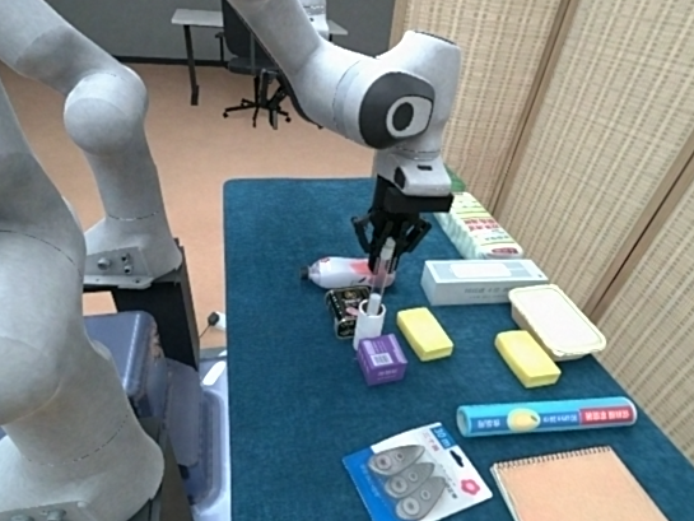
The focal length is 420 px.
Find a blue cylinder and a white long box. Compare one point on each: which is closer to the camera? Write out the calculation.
Blue cylinder: at (616, 417), depth ≈ 68.0 cm
White long box: at (485, 280), depth ≈ 89.5 cm
Comparison: 68.0 < 89.5
Closer to the camera: blue cylinder
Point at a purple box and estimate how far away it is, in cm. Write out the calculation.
Location: (372, 354)
Edge pixels: (377, 336), (386, 381)
Size in pixels = sqrt((386 - 377)^2 + (381 - 336)^2) = 46 px
Physical size ≈ 8.1 cm
Distance from the camera = focal length * physical size / size in pixels = 420 * 8.1 / 46 = 74.0 cm
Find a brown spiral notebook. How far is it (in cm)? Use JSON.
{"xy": [595, 493], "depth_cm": 60.2}
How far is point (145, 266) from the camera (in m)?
0.858
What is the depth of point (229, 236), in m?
1.058
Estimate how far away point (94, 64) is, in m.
0.697
